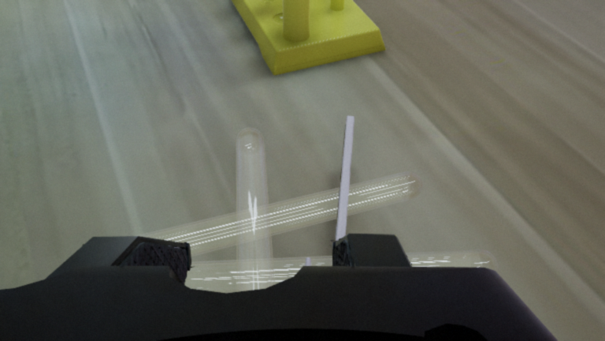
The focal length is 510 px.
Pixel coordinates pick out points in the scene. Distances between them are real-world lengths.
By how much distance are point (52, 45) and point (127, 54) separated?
0.175ft

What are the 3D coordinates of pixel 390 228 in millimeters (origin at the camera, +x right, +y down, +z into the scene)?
(41, 27, 238)

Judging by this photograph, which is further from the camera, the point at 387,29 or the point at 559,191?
the point at 387,29

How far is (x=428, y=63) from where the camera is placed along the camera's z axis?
33.0 centimetres

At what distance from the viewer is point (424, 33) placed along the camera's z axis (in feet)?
1.17

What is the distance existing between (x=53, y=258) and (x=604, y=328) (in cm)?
23.5

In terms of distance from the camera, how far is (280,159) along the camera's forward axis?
10.56 inches

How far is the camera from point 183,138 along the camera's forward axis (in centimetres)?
27.9

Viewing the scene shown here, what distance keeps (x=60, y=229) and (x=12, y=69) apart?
0.14 meters

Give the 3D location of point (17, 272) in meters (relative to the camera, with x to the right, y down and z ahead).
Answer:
(-0.123, 0.044, 0.219)

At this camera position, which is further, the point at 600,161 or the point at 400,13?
the point at 400,13

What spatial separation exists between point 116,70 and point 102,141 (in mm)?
66

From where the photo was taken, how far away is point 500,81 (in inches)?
12.51

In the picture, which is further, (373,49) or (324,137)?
(373,49)

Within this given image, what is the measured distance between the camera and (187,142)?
27.6 centimetres

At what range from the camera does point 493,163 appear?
0.881 ft

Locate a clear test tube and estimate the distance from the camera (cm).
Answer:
(250, 249), 19.5 cm

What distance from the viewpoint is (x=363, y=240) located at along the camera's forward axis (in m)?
0.07
